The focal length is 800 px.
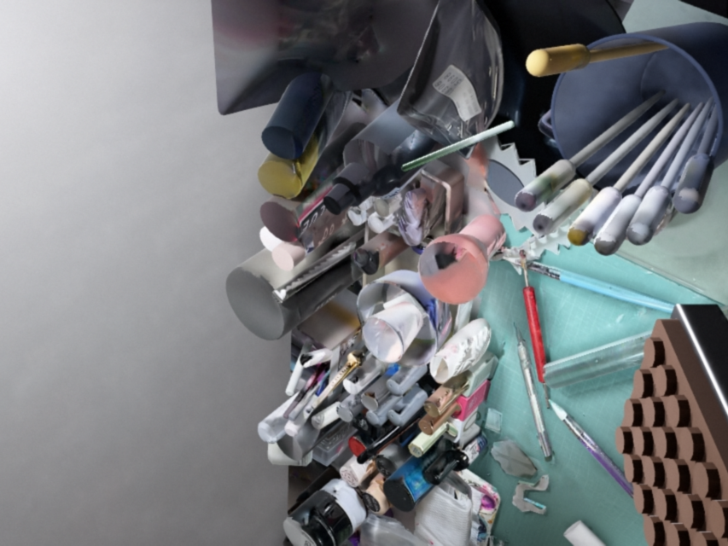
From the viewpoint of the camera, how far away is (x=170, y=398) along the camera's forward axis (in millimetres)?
798

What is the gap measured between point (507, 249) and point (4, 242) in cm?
37.5

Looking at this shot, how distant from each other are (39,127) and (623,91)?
0.387 metres

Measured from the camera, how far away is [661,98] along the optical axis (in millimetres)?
494

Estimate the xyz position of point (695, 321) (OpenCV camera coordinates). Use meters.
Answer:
(0.034, 0.005, 0.082)

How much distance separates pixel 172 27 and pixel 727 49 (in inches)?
15.35

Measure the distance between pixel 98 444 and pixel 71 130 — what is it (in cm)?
31.5

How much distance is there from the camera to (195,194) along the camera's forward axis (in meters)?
0.701

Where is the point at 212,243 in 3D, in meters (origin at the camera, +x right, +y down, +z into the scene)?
(-0.142, -0.028, 0.749)

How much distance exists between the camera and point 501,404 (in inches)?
28.53

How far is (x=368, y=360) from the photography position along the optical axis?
0.754 meters

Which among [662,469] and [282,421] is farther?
[282,421]

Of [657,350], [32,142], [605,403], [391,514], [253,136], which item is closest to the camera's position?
[657,350]

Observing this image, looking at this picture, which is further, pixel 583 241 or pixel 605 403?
pixel 605 403

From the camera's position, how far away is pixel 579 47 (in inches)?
15.54

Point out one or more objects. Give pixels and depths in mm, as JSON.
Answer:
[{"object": "clear packaging", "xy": [468, 92], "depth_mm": 533}, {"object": "white crumpled container", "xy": [455, 363], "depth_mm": 653}, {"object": "silver craft knife", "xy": [533, 396], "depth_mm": 684}]

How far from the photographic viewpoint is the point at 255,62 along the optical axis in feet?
1.820

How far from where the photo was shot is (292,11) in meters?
0.522
